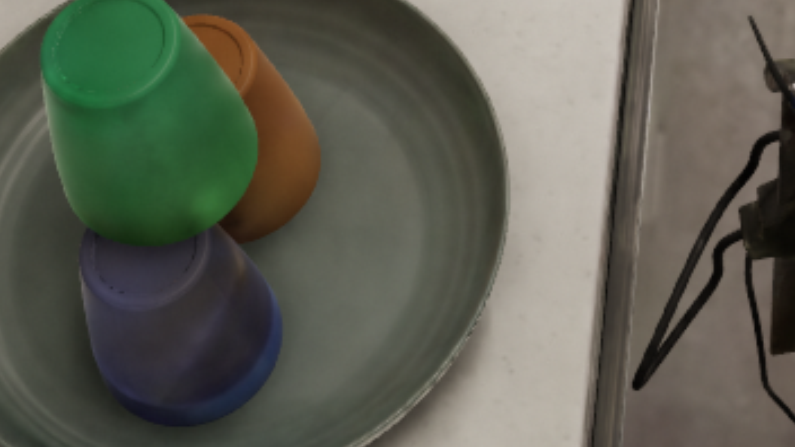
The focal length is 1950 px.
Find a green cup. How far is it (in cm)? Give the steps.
Pixel: (114, 95)
Edge pixels: (54, 157), (225, 72)
Size in pixels = sqrt((225 - 54)^2 + (157 - 72)^2) = 191 px
Real size: about 7.0 cm
Depth = focal length * real size / size in pixels = 1950 * 7.0 / 191 = 71.5 cm
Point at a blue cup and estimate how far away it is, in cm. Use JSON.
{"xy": [177, 321], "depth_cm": 71.8}
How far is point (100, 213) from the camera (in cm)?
71.5
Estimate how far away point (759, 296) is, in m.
1.680
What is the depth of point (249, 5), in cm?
86.6
